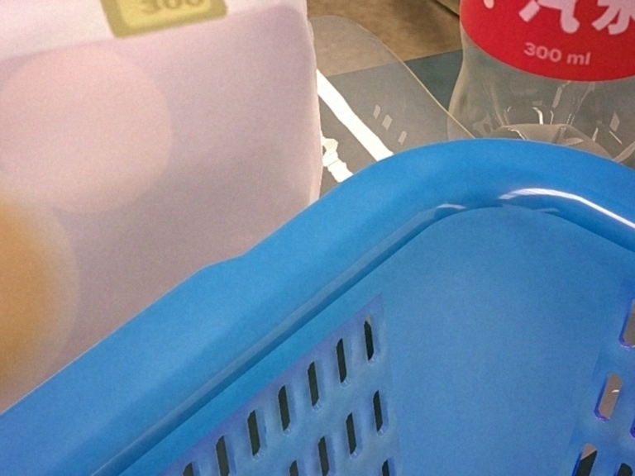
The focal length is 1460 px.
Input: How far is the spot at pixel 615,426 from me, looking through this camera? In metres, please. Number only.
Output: 0.268
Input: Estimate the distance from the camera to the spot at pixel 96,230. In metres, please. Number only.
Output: 0.314
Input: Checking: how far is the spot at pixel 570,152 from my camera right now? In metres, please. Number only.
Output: 0.269
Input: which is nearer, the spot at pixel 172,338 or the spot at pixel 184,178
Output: spot at pixel 172,338
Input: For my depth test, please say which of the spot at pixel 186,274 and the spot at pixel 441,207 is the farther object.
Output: spot at pixel 186,274
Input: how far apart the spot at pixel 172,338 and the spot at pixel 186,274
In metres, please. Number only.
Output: 0.110
